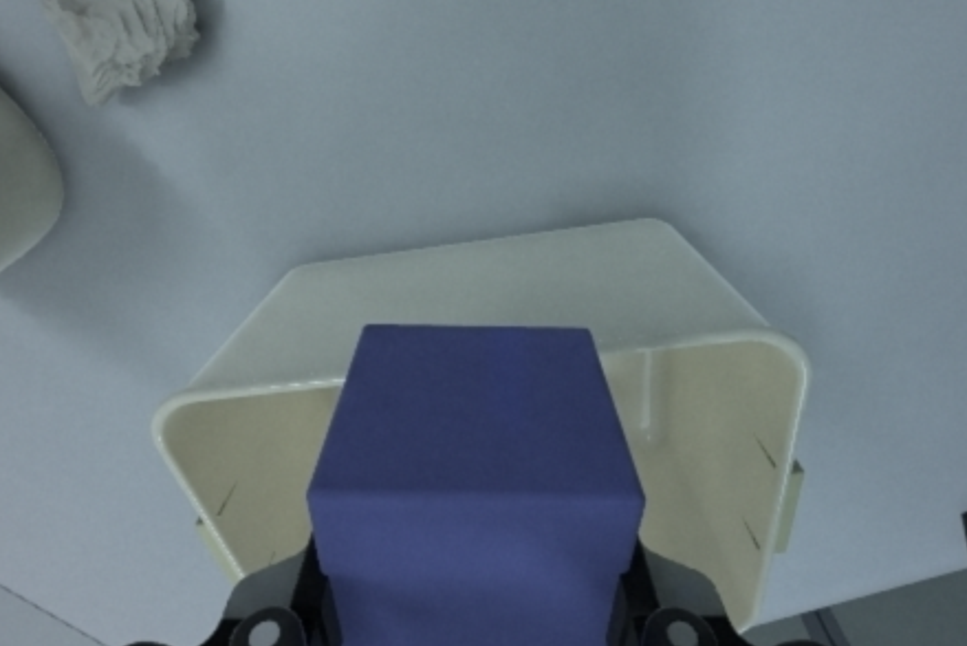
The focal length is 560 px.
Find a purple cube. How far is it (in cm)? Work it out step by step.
Position in the image: (472, 517)
Edge pixels: (306, 500), (645, 500)
Size in the image = 645 - 306 = 339 px
Physical size ≈ 5.9 cm
Distance = focal length × physical size / size in the image = 560 × 5.9 / 339 = 9.7 cm
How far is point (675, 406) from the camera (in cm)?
34.0
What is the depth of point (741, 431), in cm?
24.5
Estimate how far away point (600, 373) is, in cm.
12.7
